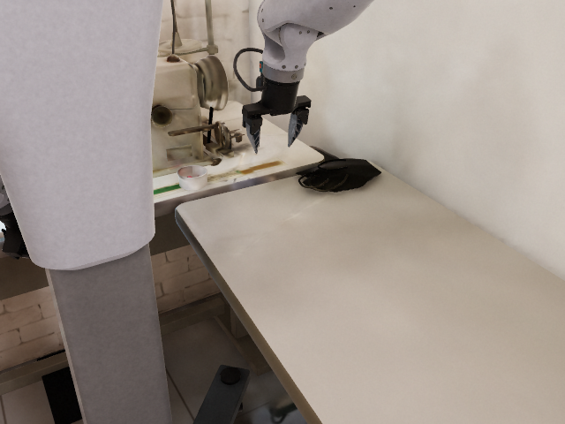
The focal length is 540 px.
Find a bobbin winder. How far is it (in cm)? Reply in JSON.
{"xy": [222, 141], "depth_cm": 126.7}
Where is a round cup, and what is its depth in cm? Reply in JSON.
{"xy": [196, 178], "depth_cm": 109.6}
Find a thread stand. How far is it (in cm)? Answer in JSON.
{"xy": [192, 48], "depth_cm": 134.6}
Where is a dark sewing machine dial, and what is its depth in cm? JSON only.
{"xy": [160, 116], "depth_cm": 112.9}
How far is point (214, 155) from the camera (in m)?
1.266
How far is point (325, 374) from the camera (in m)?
0.693
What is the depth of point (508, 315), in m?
0.796
